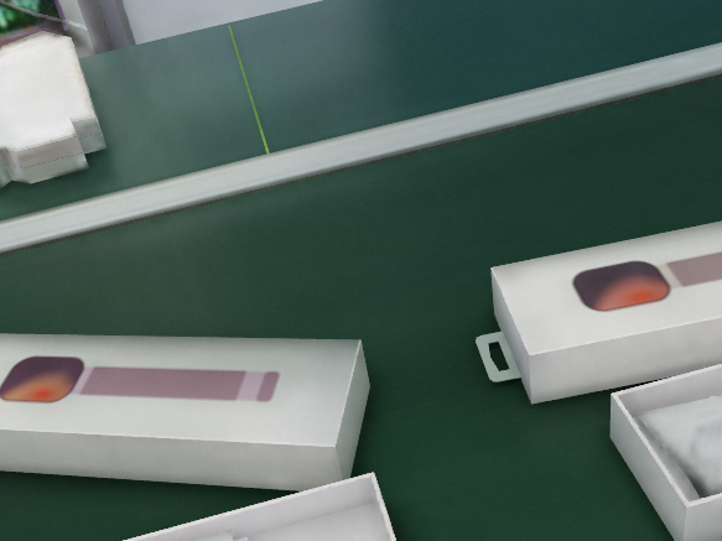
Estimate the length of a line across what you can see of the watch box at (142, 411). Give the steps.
Physical size ≈ 8.3 cm
Edges: (142, 480), (144, 335)
Size in the image = √((144 - 142)² + (480 - 335)²) = 145 px
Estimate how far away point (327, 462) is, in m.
0.44
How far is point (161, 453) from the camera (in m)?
0.47
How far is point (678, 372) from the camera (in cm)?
47.1
